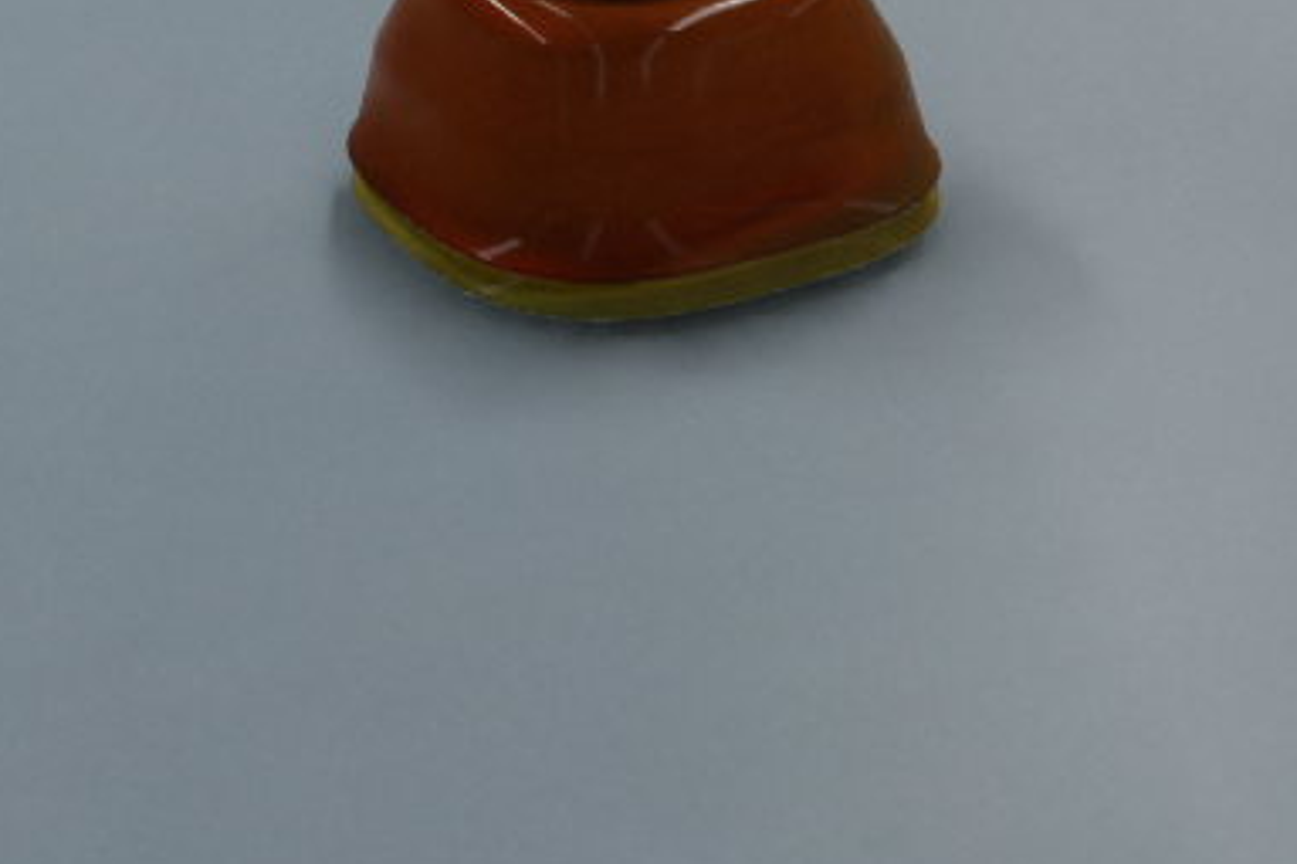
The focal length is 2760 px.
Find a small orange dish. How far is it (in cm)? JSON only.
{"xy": [641, 66], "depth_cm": 44.4}
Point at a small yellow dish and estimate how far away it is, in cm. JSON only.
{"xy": [523, 289], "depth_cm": 45.5}
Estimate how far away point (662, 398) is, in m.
0.435
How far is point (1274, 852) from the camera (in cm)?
34.3
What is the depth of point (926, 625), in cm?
38.3
